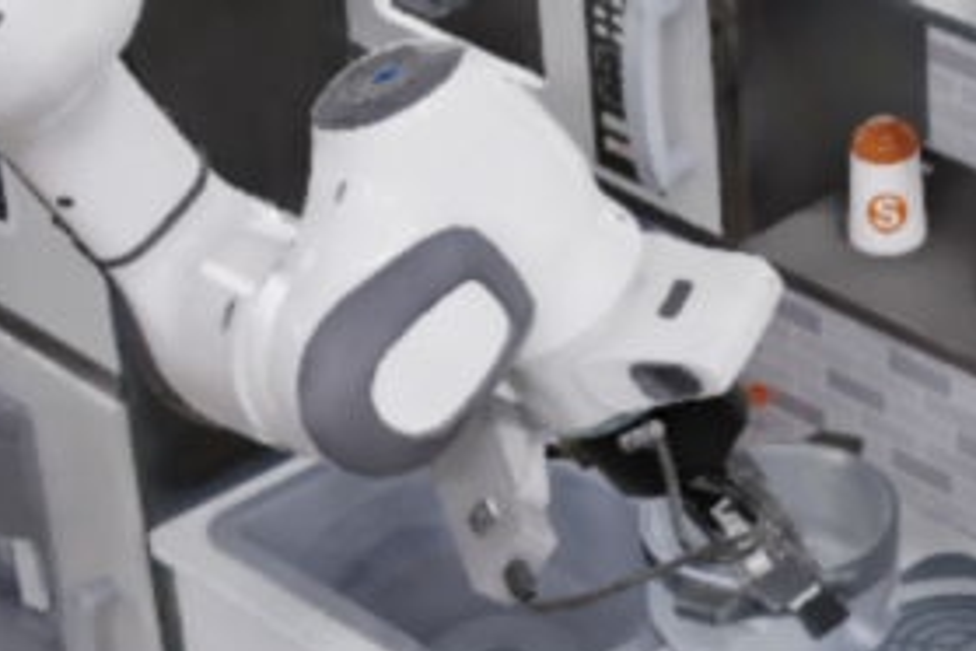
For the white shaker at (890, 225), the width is three centimetres.
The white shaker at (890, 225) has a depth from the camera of one hundred seventy-nine centimetres.
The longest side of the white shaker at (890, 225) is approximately six centimetres.
